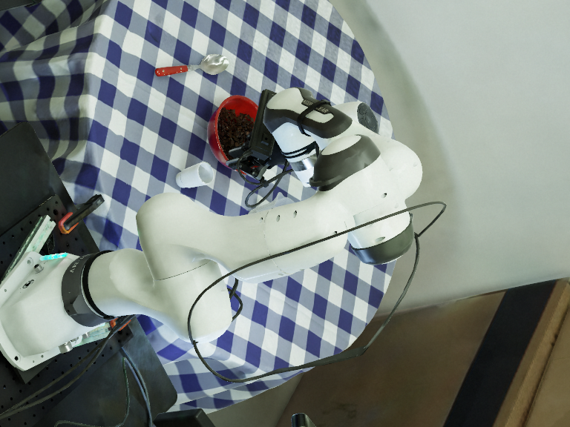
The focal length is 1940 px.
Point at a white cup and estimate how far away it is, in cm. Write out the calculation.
Position in the image: (200, 171)
Opposite edges: (176, 178), (213, 171)
Size in pixels = √((213 - 176)² + (178 - 171)²) = 38 px
Physical size ≈ 7.5 cm
Distance from the camera = focal length × physical size / size in pixels = 1940 × 7.5 / 38 = 382.9 cm
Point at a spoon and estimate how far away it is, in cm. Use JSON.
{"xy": [209, 61], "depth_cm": 389.3}
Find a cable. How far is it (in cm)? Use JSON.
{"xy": [150, 424], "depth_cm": 357.3}
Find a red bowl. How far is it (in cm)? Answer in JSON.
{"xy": [237, 104], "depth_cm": 388.4}
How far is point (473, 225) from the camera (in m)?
4.724
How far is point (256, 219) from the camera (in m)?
3.084
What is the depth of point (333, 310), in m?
4.034
